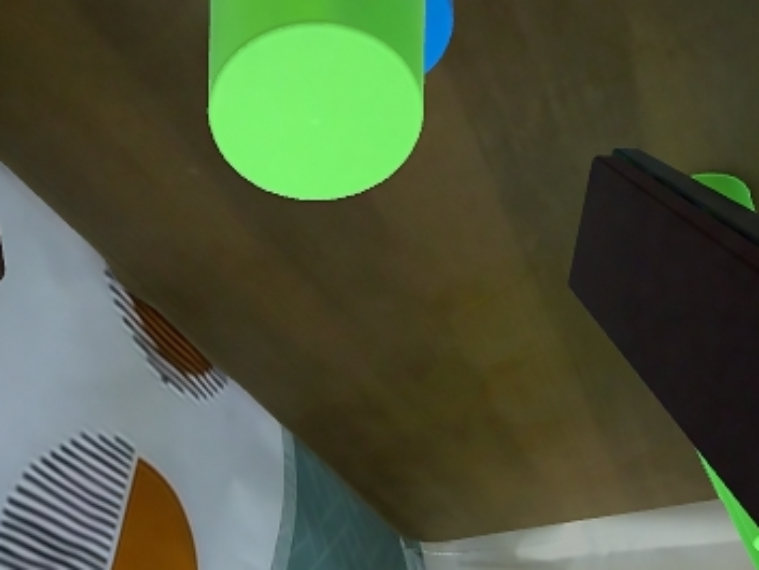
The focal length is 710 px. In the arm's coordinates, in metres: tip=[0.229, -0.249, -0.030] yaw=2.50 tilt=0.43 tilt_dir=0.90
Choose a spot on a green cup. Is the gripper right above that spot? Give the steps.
Green cup: pixel (336, 130)
Where the gripper would land: (299, 38)
Gap right in the picture ≈ 0.008 m
Gap up in the picture ≈ -0.020 m
Picture right, in the arm's axes = (cos(yaw), sin(yaw)) = (cos(2.50), sin(2.50)) = (-0.801, 0.598)
Picture up, in the arm's axes = (-sin(yaw), cos(yaw)) = (-0.598, -0.801)
Move = gap right × picture right + gap up × picture up = 0.008 × (-0.801, 0.598) + (-0.020) × (-0.598, -0.801) = (0.006, 0.021) m
Target = tip + move = (0.229, -0.249) + (0.006, 0.021) = (0.235, -0.228) m
Distance to move = √(0.006² + 0.021²) = 0.022 m
Lined up (within 0.02 m)? 0.022 ≥ 0.02, so no
